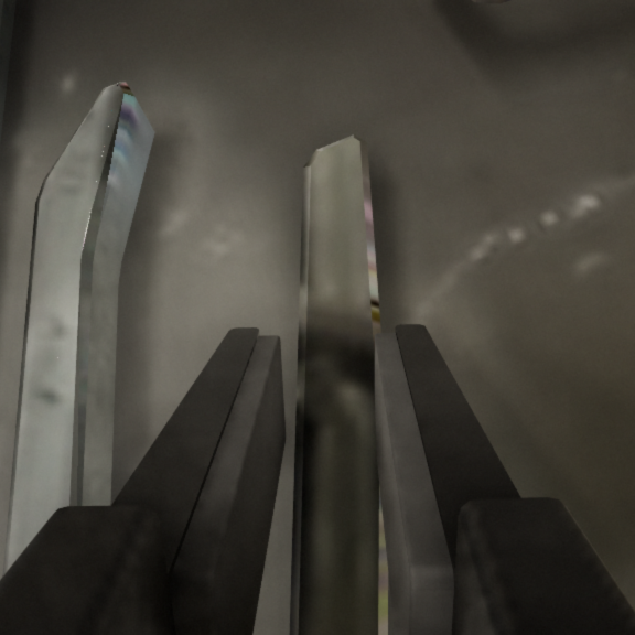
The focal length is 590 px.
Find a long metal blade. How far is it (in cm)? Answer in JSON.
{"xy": [116, 160], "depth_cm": 9.9}
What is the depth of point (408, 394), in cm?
6.7
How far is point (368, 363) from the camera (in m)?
0.090
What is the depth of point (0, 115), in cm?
11.5
